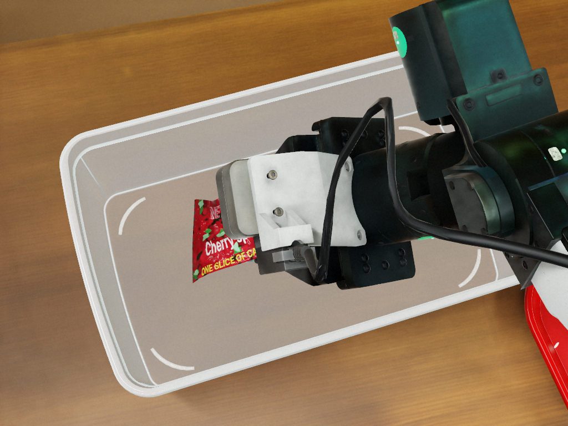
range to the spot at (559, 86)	76.3 cm
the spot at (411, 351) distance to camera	68.5 cm
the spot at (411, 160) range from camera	49.6 cm
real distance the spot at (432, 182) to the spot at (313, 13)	32.6 cm
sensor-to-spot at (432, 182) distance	48.5 cm
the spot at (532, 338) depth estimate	69.5 cm
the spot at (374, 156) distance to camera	52.2 cm
